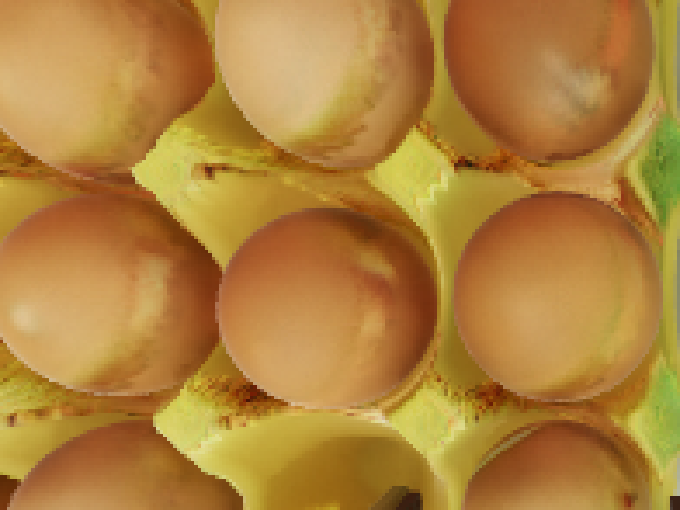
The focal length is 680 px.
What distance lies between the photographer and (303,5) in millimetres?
138

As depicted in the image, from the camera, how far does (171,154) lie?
0.15 meters

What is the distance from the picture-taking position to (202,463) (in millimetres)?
155

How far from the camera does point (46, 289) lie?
0.508ft

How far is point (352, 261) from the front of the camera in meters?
0.14

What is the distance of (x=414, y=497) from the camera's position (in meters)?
0.12

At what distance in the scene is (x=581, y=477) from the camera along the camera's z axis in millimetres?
124

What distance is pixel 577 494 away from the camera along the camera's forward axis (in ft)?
0.40
